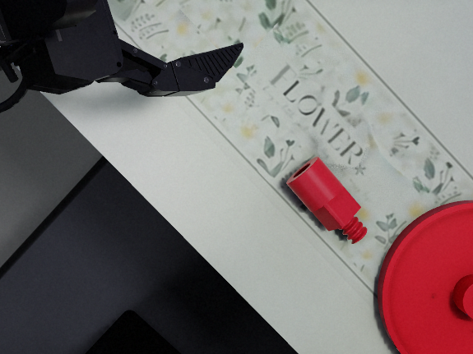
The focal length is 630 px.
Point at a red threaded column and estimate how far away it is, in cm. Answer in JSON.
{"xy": [320, 195], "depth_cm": 62.2}
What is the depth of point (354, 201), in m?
0.636
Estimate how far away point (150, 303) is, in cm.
110.6
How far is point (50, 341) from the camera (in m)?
1.113
